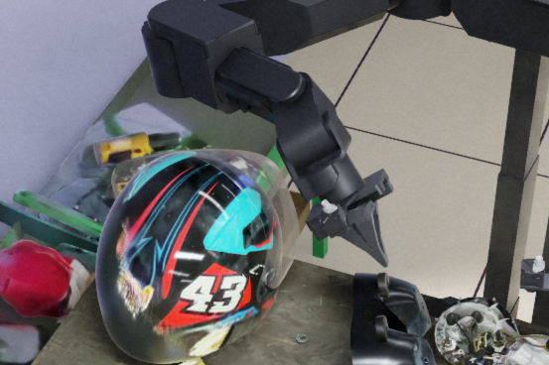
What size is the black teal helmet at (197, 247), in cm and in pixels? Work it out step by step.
True size ≈ 27.6 cm
Edges: (197, 148), (197, 358)
Size in pixels = 358 - 148 = 210 px
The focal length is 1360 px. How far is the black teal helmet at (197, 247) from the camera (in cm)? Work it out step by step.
Distance = focal length · true size / size in pixels = 1360 · 27.6 / 210 = 178.7 cm
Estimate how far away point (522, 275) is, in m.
1.451
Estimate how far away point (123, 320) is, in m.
1.726
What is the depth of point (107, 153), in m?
2.852
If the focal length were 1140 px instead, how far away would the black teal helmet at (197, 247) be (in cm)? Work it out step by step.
Distance = focal length · true size / size in pixels = 1140 · 27.6 / 210 = 149.8 cm
